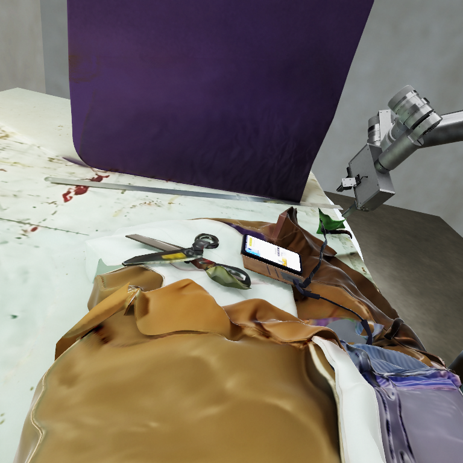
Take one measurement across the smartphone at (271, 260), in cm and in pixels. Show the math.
Physical size ≈ 16.5 cm
Edges: (241, 249), (302, 272)
Size in the image = sqrt((302 - 241)^2 + (272 - 249)^2) = 65 px
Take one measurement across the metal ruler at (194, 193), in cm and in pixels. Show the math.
Physical size ≈ 102.0 cm
Edges: (47, 180), (340, 206)
Size in the image = sqrt((340 - 47)^2 + (206 - 180)^2) = 294 px
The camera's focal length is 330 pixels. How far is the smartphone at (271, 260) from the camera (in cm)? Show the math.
Distance from the camera = focal length * physical size / size in the image = 330 * 16.5 / 65 = 83.8 cm
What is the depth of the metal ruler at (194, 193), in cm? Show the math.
Distance from the camera = focal length * physical size / size in the image = 330 * 102.0 / 294 = 114.5 cm
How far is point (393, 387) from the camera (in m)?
0.420
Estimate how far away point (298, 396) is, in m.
0.303
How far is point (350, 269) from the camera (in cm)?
90.7
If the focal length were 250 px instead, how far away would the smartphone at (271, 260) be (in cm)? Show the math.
Distance from the camera = focal length * physical size / size in the image = 250 * 16.5 / 65 = 63.5 cm
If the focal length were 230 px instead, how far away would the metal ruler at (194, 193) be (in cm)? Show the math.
Distance from the camera = focal length * physical size / size in the image = 230 * 102.0 / 294 = 79.8 cm
